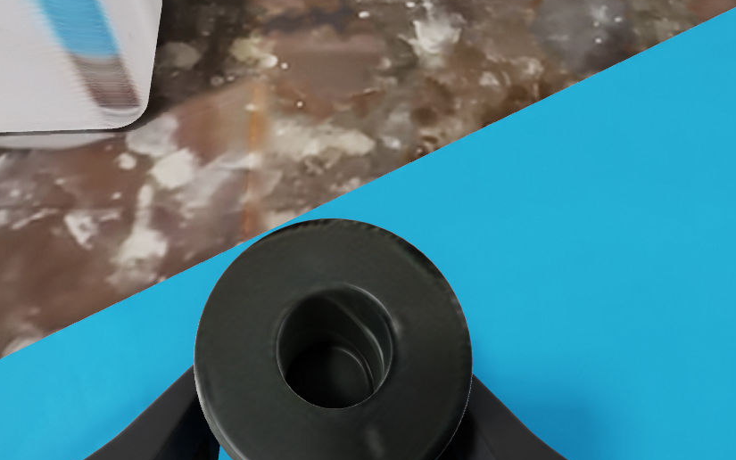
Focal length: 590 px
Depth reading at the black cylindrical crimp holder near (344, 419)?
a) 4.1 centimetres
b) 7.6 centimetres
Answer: b
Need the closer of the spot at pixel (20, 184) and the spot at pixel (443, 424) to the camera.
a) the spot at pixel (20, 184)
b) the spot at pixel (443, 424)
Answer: b
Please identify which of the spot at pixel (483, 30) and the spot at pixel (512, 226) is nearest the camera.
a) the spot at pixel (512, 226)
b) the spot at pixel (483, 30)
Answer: a
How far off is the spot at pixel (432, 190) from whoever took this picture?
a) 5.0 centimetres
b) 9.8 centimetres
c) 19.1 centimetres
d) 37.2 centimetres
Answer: c
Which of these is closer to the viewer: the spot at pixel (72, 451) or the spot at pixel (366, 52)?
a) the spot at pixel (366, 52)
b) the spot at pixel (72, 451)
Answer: b
